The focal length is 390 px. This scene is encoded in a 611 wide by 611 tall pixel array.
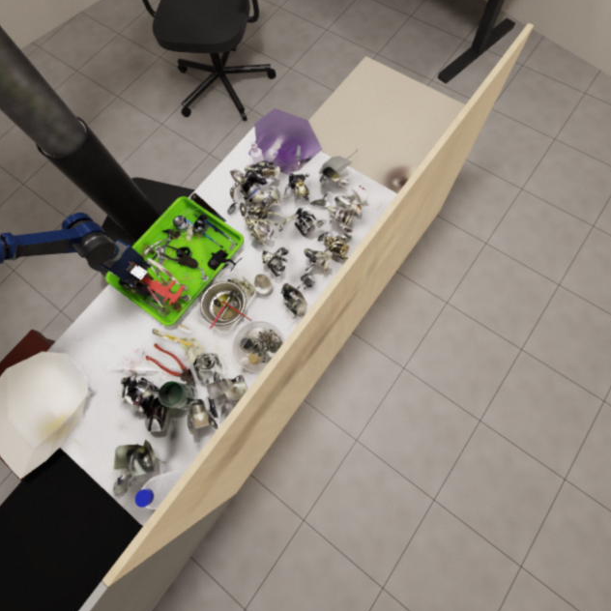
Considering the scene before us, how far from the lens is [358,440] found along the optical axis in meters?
1.779

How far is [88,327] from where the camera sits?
1228 mm

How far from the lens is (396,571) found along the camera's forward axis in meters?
1.627

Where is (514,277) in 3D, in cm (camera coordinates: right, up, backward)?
(105.9, 14.3, -194.8)

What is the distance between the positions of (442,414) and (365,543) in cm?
63.6

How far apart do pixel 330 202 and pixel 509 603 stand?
171.0cm

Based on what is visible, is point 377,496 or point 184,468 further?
point 377,496

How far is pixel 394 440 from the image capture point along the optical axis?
69.65 inches

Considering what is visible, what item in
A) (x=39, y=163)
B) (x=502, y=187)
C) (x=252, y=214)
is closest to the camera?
(x=252, y=214)

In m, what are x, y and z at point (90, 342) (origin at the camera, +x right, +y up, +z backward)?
(-0.667, -0.113, -1.213)

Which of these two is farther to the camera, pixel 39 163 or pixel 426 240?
pixel 39 163

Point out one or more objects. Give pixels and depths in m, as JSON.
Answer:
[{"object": "cream-white faceted shell", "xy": [23, 438], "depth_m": 1.083}, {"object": "green plastic tray", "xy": [176, 271], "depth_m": 1.257}, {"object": "metal bowl", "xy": [206, 303], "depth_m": 1.204}]

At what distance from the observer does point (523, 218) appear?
2039mm

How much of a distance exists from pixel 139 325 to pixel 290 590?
1262 mm

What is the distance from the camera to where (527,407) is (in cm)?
177.2

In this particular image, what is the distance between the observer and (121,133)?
237.2 cm

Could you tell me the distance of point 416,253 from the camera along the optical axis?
202.0cm

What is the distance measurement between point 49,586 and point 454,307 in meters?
1.823
